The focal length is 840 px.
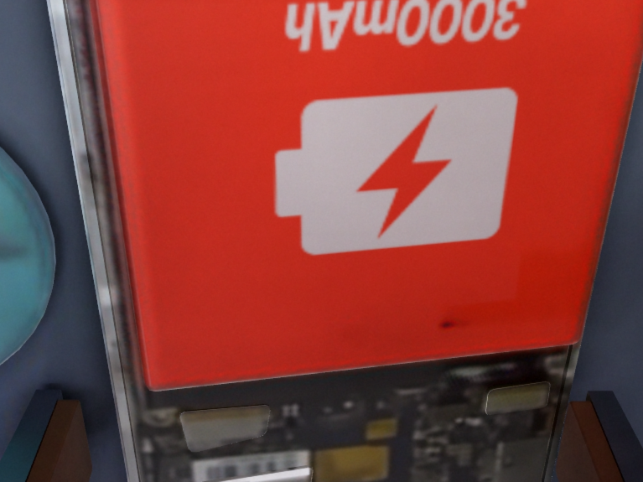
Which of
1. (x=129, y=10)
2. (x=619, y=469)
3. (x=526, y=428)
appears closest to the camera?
(x=129, y=10)

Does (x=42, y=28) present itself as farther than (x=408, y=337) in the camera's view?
No

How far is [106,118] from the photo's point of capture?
100mm

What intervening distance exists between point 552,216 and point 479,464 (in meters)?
0.048

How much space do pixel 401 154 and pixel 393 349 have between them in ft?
0.104

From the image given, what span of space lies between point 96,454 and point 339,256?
0.056 m

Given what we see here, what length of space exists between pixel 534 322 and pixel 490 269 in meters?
0.013

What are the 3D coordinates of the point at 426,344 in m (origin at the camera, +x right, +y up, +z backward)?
(0.016, -0.015, -0.125)

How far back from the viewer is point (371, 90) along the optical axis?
103mm

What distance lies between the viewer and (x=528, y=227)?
117 millimetres

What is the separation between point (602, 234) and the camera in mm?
120

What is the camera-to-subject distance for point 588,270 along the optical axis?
123 millimetres

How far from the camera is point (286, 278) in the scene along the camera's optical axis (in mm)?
115

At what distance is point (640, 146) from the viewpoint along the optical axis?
0.408 feet

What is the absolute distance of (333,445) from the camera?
5.27 inches

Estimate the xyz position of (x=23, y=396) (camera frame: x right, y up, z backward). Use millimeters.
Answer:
(-46, -24, -129)

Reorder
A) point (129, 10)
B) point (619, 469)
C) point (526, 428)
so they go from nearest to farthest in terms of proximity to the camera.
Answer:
point (129, 10), point (619, 469), point (526, 428)

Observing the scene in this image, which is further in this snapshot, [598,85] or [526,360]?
[526,360]

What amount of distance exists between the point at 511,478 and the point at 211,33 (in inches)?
3.66

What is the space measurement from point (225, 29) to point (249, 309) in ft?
0.129

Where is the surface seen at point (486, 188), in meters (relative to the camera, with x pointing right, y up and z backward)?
(0.022, 0.007, -0.113)

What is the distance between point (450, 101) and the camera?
0.345ft
